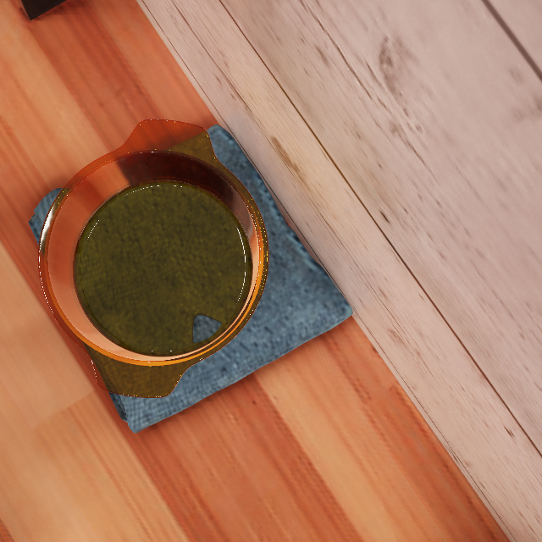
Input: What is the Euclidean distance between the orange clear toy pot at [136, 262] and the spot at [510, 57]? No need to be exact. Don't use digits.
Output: Twenty-three centimetres
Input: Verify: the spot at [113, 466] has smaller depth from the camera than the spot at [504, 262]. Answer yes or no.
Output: No
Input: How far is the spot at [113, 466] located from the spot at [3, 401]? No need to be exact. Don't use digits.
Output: Five centimetres
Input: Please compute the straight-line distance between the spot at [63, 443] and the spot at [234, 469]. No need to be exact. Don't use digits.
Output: Seven centimetres
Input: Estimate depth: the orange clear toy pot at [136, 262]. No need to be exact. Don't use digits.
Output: Thirty centimetres
